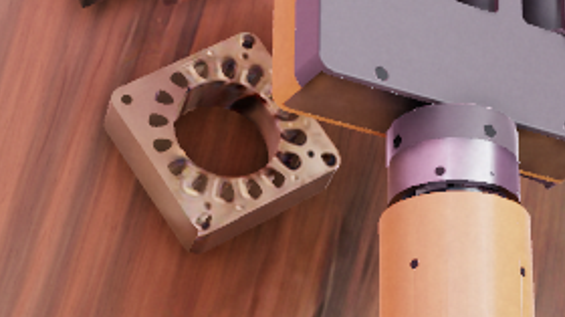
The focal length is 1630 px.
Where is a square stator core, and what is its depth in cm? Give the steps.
Location: (164, 166)
Opposite edges: (171, 65), (272, 216)
Size in pixels = sqrt((272 - 171)^2 + (216 - 65)^2) = 182 px
Physical size ≈ 7.8 cm
Depth = focal length * physical size / size in pixels = 1630 * 7.8 / 182 = 69.9 cm
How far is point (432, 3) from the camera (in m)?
0.56
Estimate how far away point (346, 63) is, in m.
0.53
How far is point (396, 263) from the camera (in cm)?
53.0
